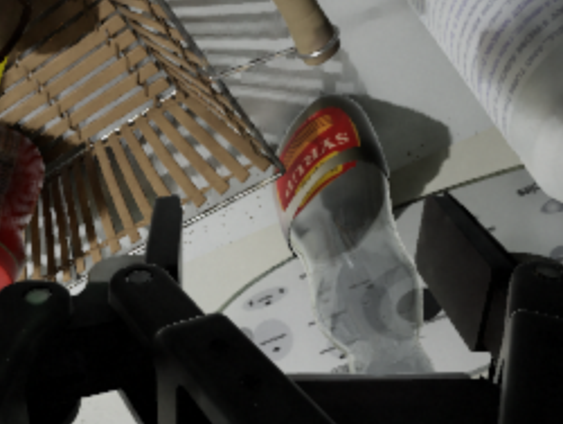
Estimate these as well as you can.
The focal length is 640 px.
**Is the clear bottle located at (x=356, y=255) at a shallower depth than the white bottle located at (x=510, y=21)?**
no

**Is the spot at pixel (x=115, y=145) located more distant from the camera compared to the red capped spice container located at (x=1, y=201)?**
yes

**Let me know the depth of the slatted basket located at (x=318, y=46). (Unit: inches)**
11.8 inches

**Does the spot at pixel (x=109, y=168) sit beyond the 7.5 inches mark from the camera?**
yes

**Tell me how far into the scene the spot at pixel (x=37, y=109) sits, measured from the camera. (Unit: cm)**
44.2 centimeters

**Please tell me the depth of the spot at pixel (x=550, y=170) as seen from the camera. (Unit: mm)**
280 millimeters

